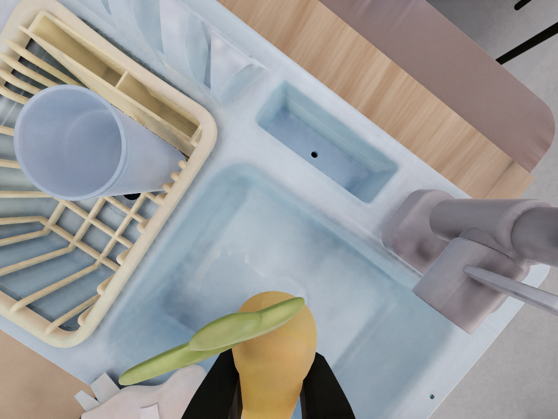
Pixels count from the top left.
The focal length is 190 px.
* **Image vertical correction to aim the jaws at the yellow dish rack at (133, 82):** up
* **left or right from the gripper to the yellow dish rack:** left
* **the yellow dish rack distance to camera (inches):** 4.7
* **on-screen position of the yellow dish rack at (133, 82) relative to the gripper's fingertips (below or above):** above
